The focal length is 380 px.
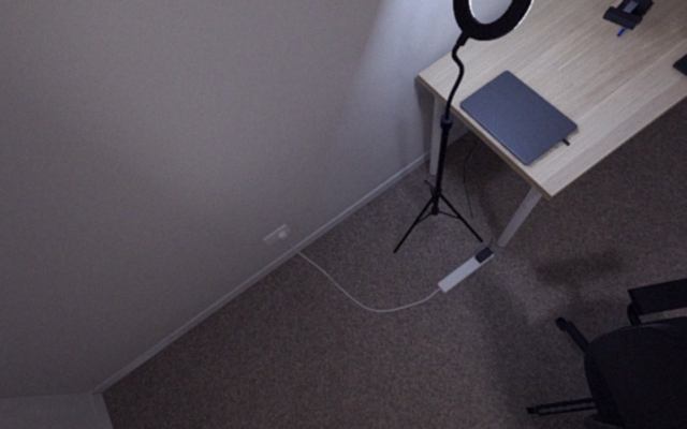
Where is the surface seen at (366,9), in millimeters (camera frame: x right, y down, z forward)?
(62, -555, 1035)

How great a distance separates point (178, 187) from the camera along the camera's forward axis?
113.1cm

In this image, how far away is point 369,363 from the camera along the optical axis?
1707mm

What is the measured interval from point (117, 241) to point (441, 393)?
4.472 ft

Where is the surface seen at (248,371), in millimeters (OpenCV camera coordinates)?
(-441, 730, 1782)

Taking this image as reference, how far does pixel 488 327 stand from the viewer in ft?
5.507

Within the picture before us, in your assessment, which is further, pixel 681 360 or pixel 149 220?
pixel 149 220

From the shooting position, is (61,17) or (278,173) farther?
(278,173)

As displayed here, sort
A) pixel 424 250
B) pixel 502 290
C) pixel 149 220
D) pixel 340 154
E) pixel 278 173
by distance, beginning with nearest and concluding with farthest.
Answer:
pixel 149 220 < pixel 278 173 < pixel 340 154 < pixel 502 290 < pixel 424 250

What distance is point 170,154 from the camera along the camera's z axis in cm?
102.2

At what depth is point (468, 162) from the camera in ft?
6.518

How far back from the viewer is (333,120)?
51.99 inches

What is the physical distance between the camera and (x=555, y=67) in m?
1.266

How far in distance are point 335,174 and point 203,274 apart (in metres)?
0.689

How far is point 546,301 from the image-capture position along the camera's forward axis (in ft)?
5.505

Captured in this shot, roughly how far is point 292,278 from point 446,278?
74.1 centimetres

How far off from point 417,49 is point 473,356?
1257mm
